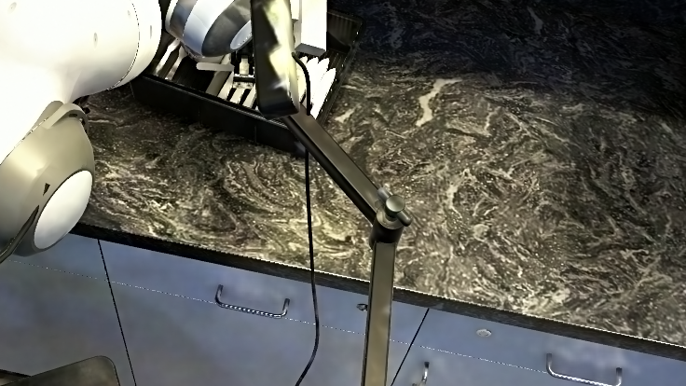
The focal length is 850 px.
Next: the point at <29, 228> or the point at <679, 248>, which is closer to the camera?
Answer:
the point at <29, 228>
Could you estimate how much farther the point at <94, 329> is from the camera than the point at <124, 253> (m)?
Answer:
0.27 m
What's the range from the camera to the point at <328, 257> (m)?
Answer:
1.17 m
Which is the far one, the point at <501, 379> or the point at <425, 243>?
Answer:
the point at <501, 379>
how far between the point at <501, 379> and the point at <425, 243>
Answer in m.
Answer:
0.32 m
